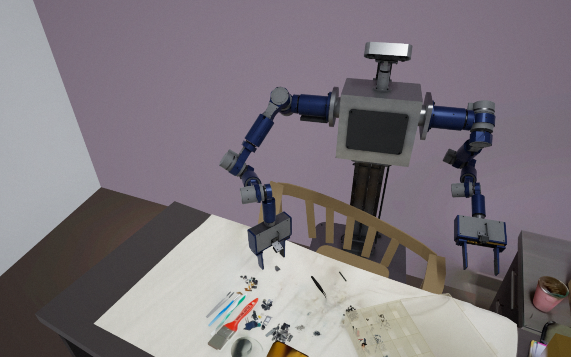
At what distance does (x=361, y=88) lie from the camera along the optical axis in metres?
1.348

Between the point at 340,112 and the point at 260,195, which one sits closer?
the point at 260,195

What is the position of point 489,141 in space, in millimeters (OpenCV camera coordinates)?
(711, -128, 1269)

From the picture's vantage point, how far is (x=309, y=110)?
1413 mm

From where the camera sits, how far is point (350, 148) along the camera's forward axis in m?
1.406

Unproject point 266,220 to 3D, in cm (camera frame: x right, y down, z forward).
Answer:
(-6.1, 13.7, 120.4)

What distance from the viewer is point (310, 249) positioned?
2.016m

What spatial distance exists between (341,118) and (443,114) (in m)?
0.364

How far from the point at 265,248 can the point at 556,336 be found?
32.30 inches

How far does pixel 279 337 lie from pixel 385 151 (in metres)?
0.754

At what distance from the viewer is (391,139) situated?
1342 mm

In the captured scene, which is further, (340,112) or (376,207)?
(376,207)

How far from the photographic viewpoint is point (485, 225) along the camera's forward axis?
1243 millimetres

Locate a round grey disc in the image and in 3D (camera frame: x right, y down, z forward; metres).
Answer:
(244, 348), at (-0.119, 0.491, 1.060)

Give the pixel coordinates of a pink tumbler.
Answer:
(537, 297)

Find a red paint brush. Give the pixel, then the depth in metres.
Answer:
[233,327], 1.127 metres

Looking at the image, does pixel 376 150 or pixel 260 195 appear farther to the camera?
pixel 376 150

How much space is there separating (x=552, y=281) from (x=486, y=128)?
21.17 inches

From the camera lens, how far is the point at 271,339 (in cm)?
110.5

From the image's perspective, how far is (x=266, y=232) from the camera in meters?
1.214
